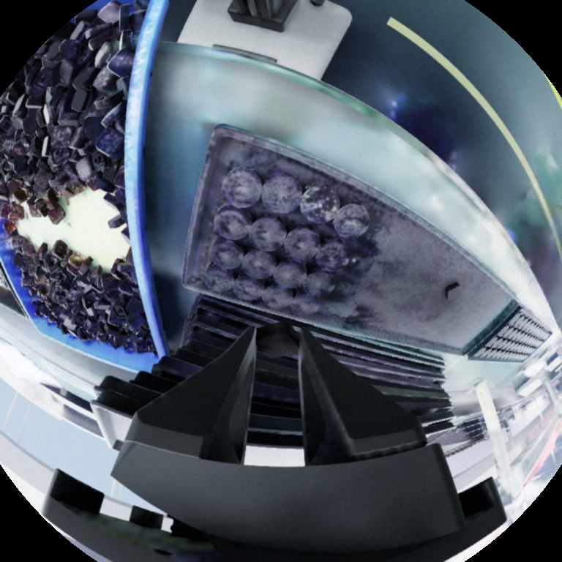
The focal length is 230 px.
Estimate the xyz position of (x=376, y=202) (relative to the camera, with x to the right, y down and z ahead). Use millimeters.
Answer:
(76, -63, 166)

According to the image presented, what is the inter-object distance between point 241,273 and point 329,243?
0.085 meters

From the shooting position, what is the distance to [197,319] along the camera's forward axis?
20.0 centimetres

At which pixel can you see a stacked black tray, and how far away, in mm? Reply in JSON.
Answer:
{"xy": [149, 395], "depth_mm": 113}

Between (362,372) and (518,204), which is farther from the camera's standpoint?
(518,204)

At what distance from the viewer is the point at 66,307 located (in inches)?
8.88

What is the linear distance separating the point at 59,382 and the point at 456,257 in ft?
4.579

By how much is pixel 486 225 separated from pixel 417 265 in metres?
0.112

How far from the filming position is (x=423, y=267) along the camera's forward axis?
0.206 meters

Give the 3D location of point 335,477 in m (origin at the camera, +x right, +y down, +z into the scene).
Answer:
(0.010, 0.036, 0.031)

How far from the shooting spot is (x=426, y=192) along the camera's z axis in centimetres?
17.4

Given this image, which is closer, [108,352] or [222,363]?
[222,363]

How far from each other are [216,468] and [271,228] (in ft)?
0.520

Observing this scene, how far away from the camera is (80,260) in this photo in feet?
0.682

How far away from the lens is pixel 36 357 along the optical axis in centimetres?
50.8

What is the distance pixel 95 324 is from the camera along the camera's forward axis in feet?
0.800

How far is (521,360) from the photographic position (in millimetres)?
397

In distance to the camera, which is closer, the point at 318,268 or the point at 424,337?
the point at 318,268
